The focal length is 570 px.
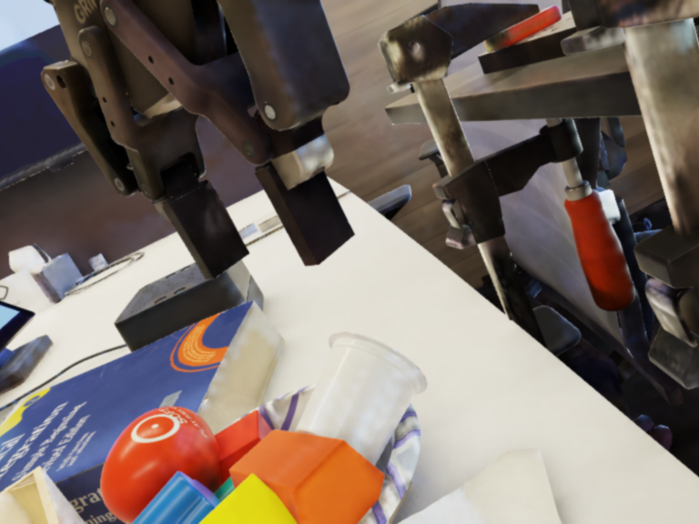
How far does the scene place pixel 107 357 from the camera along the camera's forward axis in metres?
0.736

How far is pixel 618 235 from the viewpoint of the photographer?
826mm

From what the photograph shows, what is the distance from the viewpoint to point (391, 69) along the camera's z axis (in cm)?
32.7

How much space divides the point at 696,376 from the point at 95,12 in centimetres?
22.3

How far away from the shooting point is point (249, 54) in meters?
0.155

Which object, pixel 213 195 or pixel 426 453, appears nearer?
pixel 213 195

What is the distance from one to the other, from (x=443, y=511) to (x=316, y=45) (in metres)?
0.174

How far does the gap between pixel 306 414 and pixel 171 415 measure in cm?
7.6

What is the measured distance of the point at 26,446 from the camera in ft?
1.421

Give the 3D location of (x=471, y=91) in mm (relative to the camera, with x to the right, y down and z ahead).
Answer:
(71, -99, 326)

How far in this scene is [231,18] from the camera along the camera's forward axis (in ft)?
0.500

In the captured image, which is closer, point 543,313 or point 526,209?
point 543,313

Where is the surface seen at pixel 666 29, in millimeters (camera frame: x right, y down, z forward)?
(81, -59, 142)

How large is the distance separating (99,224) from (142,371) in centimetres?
125.9

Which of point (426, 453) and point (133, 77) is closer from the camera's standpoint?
point (133, 77)

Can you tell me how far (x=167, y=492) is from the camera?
0.775ft

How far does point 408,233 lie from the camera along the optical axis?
2.068 metres

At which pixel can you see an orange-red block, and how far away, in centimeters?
(310, 461), 21.3 centimeters
